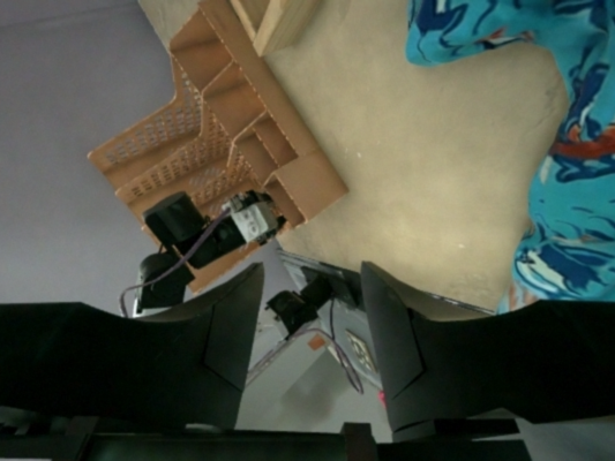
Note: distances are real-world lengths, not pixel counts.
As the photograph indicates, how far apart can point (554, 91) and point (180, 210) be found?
1.308 feet

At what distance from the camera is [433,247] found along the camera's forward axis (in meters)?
0.327

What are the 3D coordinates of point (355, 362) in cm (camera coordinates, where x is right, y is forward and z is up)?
(17.2, 91.1, -47.2)

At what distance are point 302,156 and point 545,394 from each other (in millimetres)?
361

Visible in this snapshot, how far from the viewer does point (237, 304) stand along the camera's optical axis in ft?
0.340

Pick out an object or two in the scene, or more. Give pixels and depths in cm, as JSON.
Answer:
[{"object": "flat patterned slab", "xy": [357, 346], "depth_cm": 75.5}, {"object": "orange compartment basket", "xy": [234, 62], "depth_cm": 35.8}]

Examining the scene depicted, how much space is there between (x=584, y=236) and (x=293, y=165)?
29.3cm

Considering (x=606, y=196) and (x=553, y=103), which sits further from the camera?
(x=553, y=103)

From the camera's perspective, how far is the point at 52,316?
0.034 metres

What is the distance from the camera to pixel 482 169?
230 mm

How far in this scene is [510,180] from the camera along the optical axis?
0.716 feet

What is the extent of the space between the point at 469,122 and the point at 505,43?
8.3 centimetres

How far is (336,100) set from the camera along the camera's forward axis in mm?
311

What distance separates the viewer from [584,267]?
17.1 cm

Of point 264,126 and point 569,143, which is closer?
point 569,143

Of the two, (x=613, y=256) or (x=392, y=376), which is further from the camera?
(x=613, y=256)

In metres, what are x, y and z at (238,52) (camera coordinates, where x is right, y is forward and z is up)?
(-0.097, 0.351, 0.248)

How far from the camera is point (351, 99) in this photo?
0.293 m
